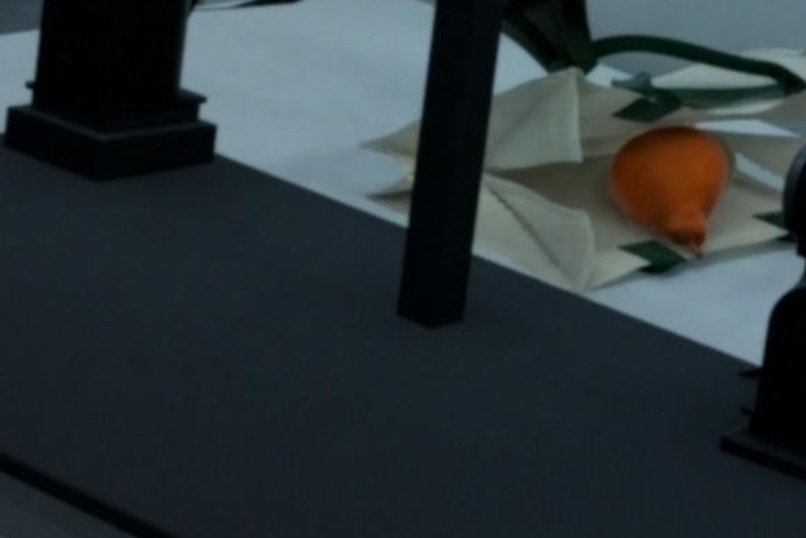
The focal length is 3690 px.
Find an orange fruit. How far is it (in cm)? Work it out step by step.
Position in the image: (676, 163)
Endpoints: (609, 167), (718, 200)
Span in the image = √((718 − 609)² + (200 − 167)²) = 114 px
Actual span ≈ 8.2 cm
Distance from the camera = focal length × actual span / span in the image = 3690 × 8.2 / 114 = 265.4 cm
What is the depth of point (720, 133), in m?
2.836
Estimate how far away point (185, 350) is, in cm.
210.3
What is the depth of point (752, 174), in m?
2.893
